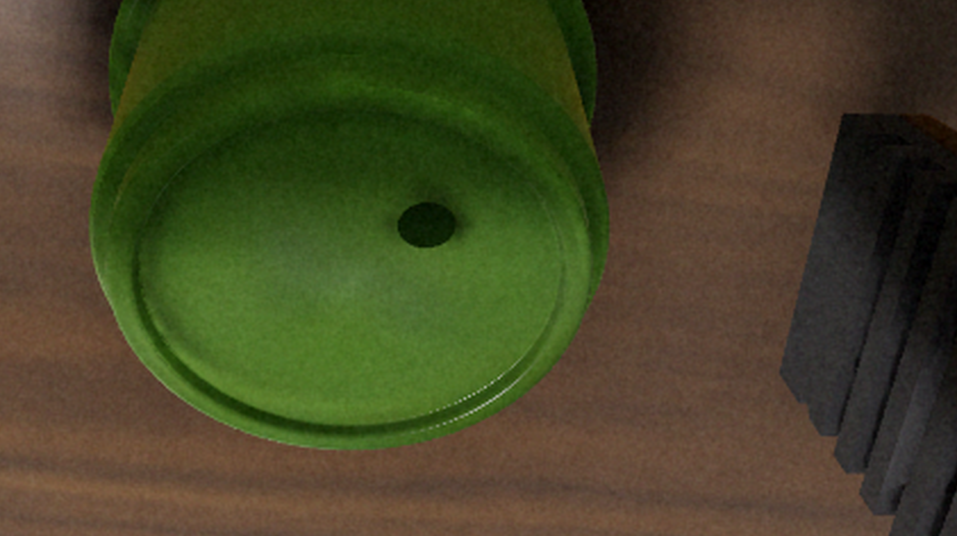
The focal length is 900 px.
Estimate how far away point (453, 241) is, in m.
0.068
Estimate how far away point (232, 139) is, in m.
0.062
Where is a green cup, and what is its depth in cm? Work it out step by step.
Position in the image: (433, 178)
Edge pixels: (104, 152), (594, 152)
Size in the image = 594 − 104 = 490 px
Real size ≈ 3.6 cm
Distance = focal length × real size ÷ size in the image = 900 × 3.6 ÷ 490 = 6.6 cm
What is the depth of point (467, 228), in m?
0.067
